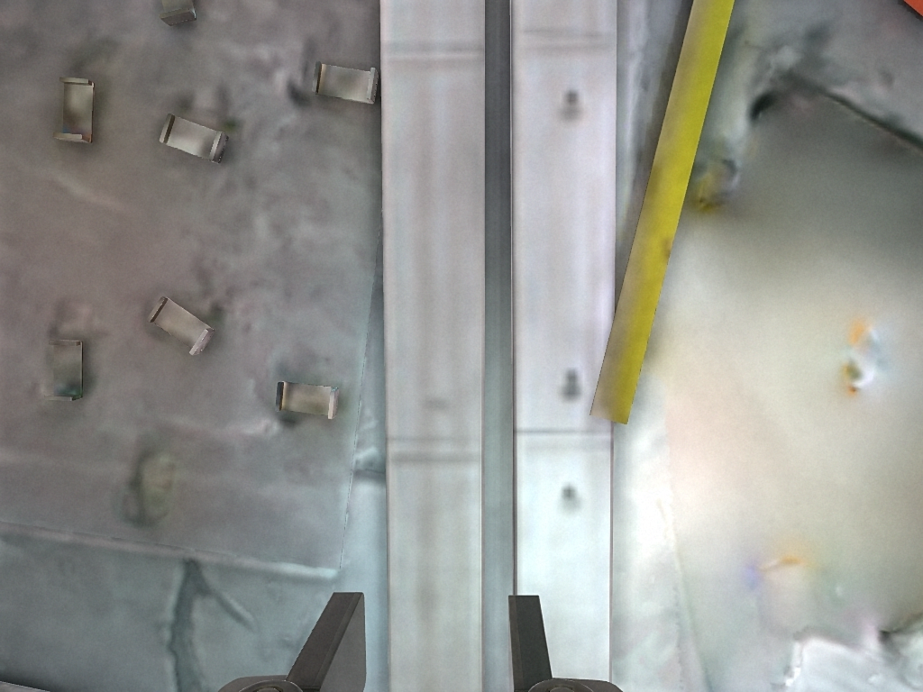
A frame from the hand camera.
the point at <525, 576> left or right of hand: Right.
vertical aim offset for the metal profile at pixel <424, 642>, gripper frame: 18 millimetres down.
the long yellow strip depth (from camera): 174 millimetres.
EE vertical move in image to aim at the long yellow strip: Up.
